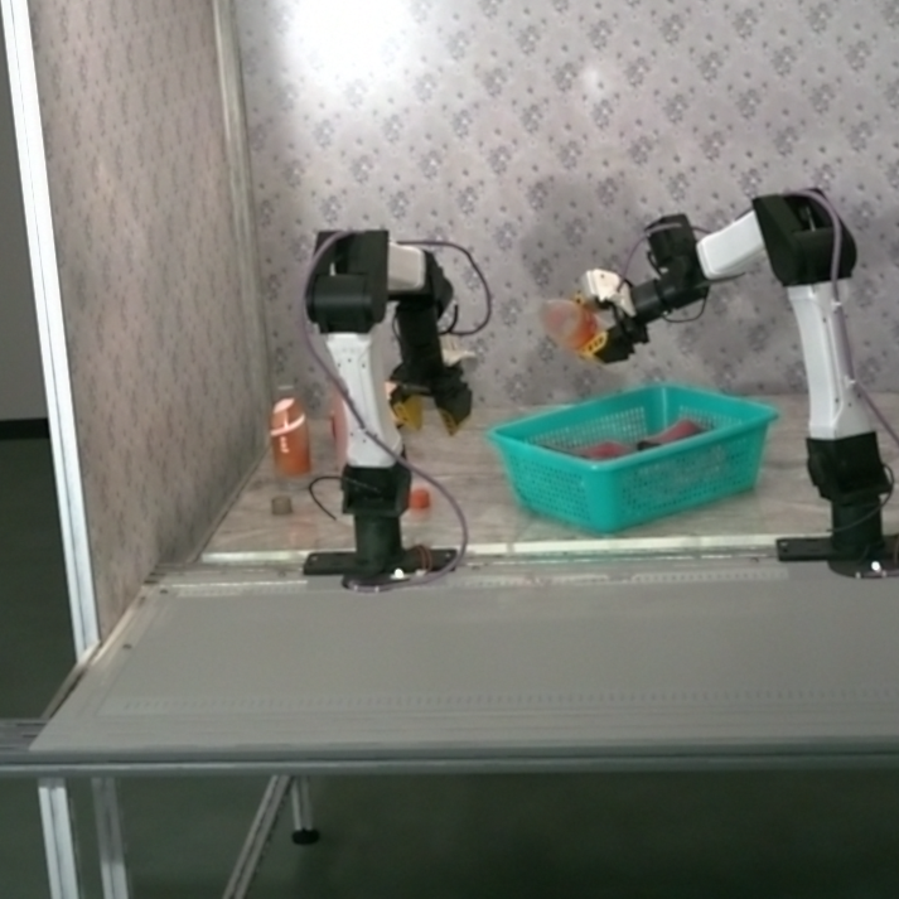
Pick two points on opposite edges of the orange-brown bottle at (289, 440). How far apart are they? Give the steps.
Physical size ≈ 15.8 cm
Edges: (285, 385), (294, 490)
Size in pixels = √((294 - 285)² + (490 - 385)²) = 105 px
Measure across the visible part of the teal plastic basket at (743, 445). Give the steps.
Physical size ≈ 38.0 cm
Edges: (514, 491), (779, 418)
Size in pixels = √((779 - 514)² + (491 - 418)²) = 275 px
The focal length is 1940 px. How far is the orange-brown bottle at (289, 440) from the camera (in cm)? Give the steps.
Depth = focal length · physical size / size in pixels = 1940 · 15.8 / 105 = 291.9 cm
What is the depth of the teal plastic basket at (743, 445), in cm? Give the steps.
Depth = focal length · physical size / size in pixels = 1940 · 38.0 / 275 = 268.1 cm
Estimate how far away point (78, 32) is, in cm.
244.7
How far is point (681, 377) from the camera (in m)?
3.246
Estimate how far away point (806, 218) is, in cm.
250.1
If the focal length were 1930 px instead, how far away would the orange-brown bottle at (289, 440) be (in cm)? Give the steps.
Depth = focal length · physical size / size in pixels = 1930 · 15.8 / 105 = 290.4 cm
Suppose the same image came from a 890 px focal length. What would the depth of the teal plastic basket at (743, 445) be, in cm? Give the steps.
Depth = focal length · physical size / size in pixels = 890 · 38.0 / 275 = 123.0 cm
